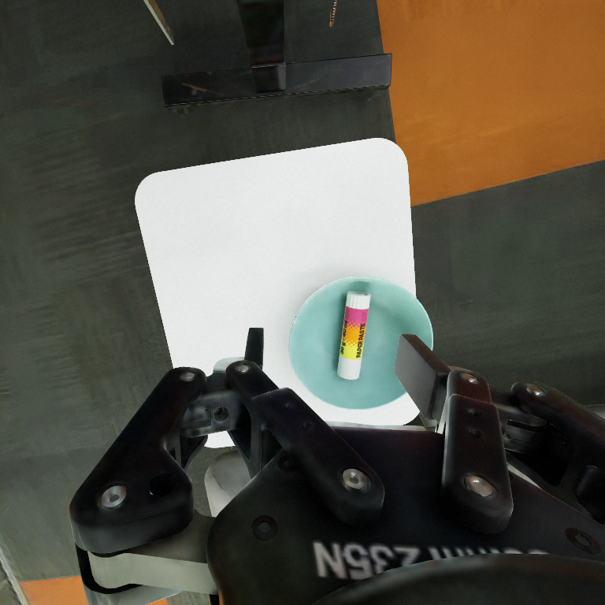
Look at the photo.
Project the fingertip-to-multicoloured glue stick vector onto the approach axis: how long is it, in inches? Roughly is fine. Just the number. Answer: 10
find the forward offset of the spot at (389, 168) from the fingertips along the tool axis
[inches] Roughly is fine. Just the number. Answer: 12
Side of the multicoloured glue stick with respect to the end effector: left or right? Answer: right
How far should the hand move laterally to line up with the spot at (389, 168), in inches? Roughly is fine. Just the number. Use signs: + is right. Answer: +5
how much to nudge the hand left or right for the spot at (356, 306)
[inches] Roughly is fine. Just the number. Use signs: + is right. Answer: +3
